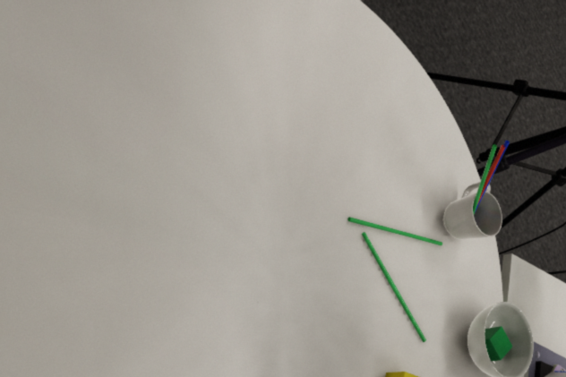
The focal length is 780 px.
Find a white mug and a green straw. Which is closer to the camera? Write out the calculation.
White mug: pixel (488, 225), depth ≈ 159.8 cm
Green straw: pixel (355, 219), depth ≈ 144.1 cm
Comparison: 144.1 < 159.8
Closer to the camera: green straw
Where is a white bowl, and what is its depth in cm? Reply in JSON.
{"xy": [490, 314], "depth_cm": 160.7}
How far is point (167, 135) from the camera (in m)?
1.229
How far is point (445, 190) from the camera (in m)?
1.635
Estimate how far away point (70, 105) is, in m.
1.134
